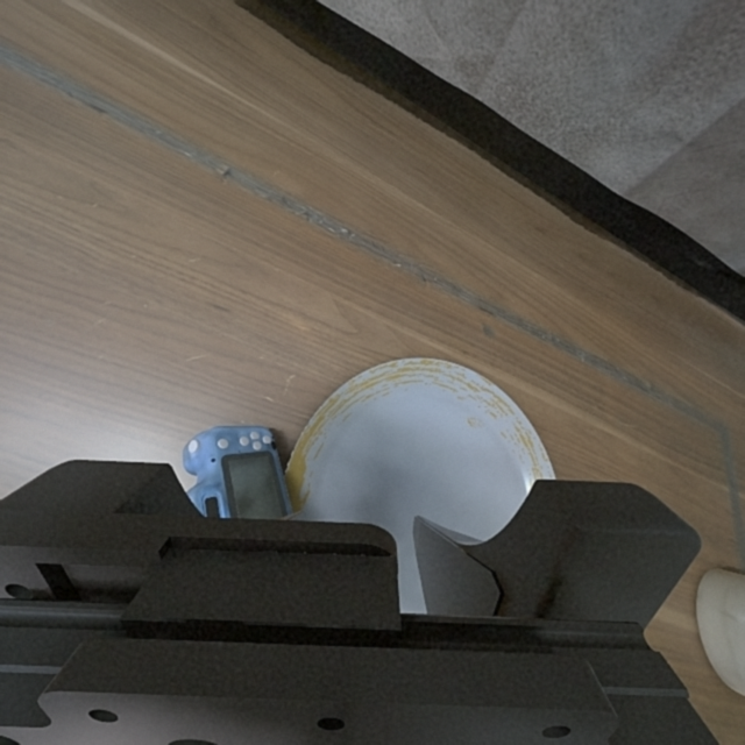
In this picture, the spot at pixel <348, 229> is left of the gripper or right? Left
Measure how far the spot at pixel <276, 272> is from the gripper's fingertips. Around 221 mm
For alignment with the spot at pixel <300, 509>, is a left correction of the hand required? Yes
How big a vertical shift, in the gripper's frame, aims the gripper at the spot at pixel <348, 229>? Up 159 mm
